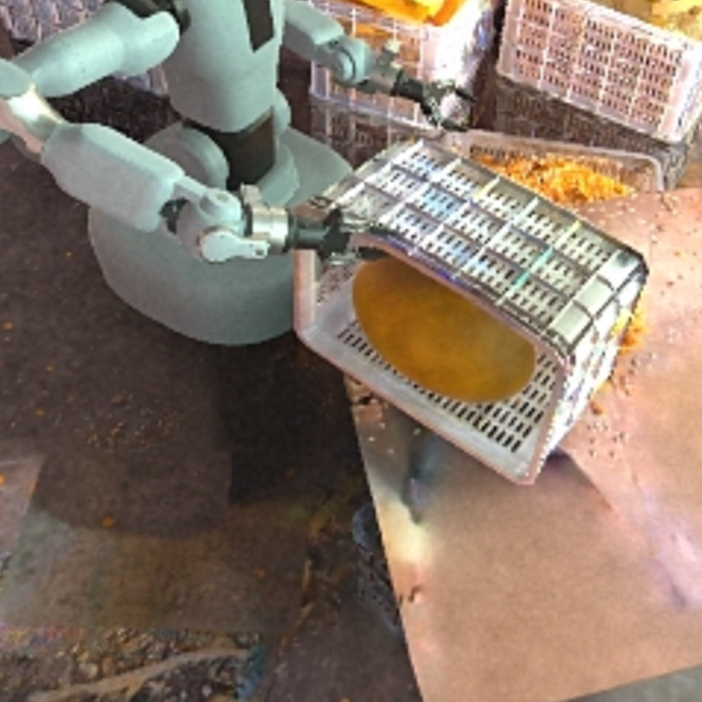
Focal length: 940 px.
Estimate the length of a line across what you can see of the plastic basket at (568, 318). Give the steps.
Physical size ≈ 58.4 cm
Edge pixels: (312, 196), (601, 383)
Apparent size = √((601 - 312)² + (383 - 196)²) = 344 px
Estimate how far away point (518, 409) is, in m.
1.690
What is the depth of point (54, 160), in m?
1.309
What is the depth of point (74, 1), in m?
2.239
